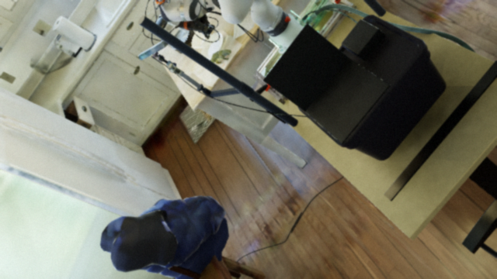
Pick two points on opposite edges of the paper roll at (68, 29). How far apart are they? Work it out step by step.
Physical span: about 30.5 cm
Edge pixels: (55, 22), (92, 44)
Span in pixels = sqrt((92 - 55)^2 + (44 - 22)^2) = 43 px
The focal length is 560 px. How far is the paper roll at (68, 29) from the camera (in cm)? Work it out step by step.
Distance from the camera = focal length * physical span / span in pixels = 560 * 30.5 / 43 = 397.2 cm
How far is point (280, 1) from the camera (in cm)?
277.1
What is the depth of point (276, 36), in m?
2.445
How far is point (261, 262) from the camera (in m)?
3.372
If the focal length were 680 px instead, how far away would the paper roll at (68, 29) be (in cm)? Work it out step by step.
Distance from the camera = focal length * physical span / span in pixels = 680 * 30.5 / 43 = 482.3 cm
